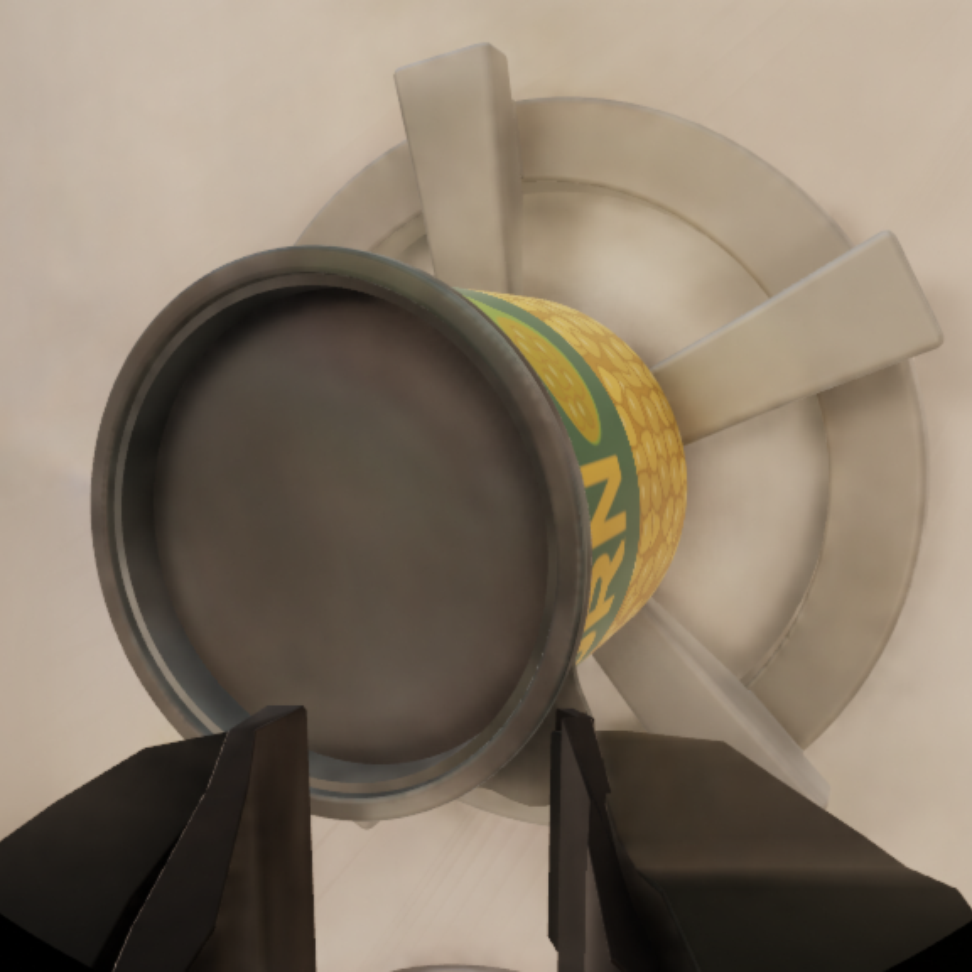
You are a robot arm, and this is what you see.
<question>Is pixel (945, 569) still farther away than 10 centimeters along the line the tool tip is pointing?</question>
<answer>no</answer>
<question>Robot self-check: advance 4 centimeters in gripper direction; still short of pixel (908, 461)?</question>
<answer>yes</answer>
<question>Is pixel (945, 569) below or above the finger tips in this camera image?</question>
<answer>Pixel (945, 569) appears above the finger tips in the camera image.</answer>
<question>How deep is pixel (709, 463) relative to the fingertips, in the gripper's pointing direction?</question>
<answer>8.8 centimeters or so.</answer>
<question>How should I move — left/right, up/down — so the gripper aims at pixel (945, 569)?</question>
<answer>7.7 centimeters to the right and 0.2 centimeters up.</answer>
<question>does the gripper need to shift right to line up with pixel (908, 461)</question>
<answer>yes</answer>
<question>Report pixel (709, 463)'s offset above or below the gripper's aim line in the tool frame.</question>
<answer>It's 1.7 centimeters up in the gripper's frame.</answer>
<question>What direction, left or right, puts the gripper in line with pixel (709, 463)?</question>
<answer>Right!</answer>
